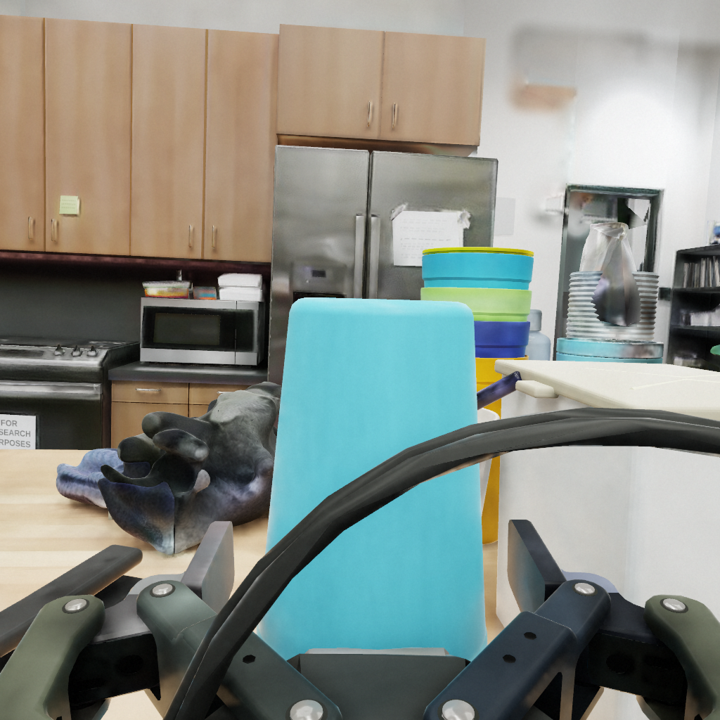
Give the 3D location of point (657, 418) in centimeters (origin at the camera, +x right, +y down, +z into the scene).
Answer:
(5.3, 1.0, 10.9)

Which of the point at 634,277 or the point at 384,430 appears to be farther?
the point at 634,277

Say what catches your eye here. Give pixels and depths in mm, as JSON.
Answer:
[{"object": "blue cup", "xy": [510, 273], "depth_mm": 454}, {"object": "crumpled dark fabric", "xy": [133, 509], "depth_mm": 435}]

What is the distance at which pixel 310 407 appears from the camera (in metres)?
0.16

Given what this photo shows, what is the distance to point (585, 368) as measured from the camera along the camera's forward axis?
1.070 ft

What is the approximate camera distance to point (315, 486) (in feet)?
0.53

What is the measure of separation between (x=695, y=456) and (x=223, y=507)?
347mm

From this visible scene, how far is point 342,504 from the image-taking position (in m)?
0.11

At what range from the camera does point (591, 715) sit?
25.0 centimetres

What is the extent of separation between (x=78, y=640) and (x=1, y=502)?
497 millimetres

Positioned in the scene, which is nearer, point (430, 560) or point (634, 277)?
point (430, 560)

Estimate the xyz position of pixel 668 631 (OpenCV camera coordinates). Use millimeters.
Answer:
(66, 58, 132)

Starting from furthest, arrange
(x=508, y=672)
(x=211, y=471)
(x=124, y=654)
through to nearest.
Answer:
1. (x=211, y=471)
2. (x=124, y=654)
3. (x=508, y=672)

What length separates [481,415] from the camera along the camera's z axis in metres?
0.40

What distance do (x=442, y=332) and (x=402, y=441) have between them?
0.099 feet

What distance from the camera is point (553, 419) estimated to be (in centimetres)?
11.1

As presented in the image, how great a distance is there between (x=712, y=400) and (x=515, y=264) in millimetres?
241

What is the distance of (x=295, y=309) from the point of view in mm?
173
